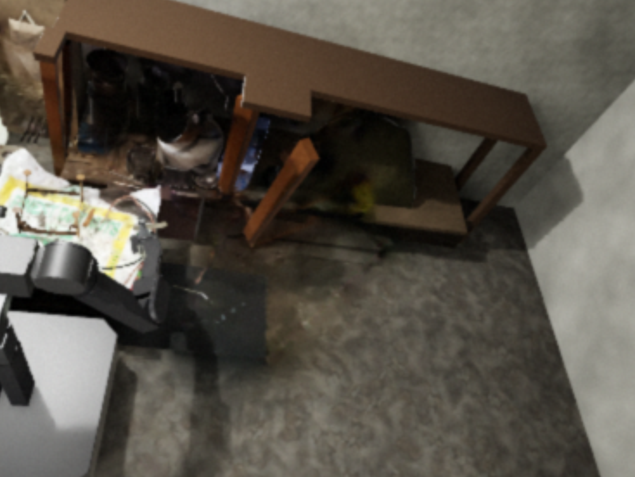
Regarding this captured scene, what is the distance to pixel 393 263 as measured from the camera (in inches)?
113.48

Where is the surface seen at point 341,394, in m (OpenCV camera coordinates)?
(0.115, 0.714, 2.341)

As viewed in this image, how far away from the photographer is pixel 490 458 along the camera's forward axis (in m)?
2.37

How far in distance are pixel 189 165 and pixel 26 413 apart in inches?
47.25

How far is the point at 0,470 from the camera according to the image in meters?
1.62

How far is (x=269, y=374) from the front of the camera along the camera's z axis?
229.9 cm

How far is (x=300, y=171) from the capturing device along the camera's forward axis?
2219 millimetres

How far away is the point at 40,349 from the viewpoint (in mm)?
1857

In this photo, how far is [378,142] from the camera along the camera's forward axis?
258.1 centimetres

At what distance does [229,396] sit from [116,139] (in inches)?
52.40

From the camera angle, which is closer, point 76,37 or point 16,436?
point 16,436

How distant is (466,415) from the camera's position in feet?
8.08

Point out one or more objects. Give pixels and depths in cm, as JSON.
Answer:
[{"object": "dark bench vice", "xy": [137, 161], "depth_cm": 225.0}, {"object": "dark sack", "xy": [357, 152], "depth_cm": 257.8}]

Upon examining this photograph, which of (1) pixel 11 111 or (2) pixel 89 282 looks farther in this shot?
(1) pixel 11 111

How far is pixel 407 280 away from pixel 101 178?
1642mm

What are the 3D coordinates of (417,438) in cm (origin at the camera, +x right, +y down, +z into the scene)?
(46.0, 90.7, 232.6)

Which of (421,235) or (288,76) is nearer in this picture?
(288,76)

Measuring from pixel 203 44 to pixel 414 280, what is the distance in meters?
1.63
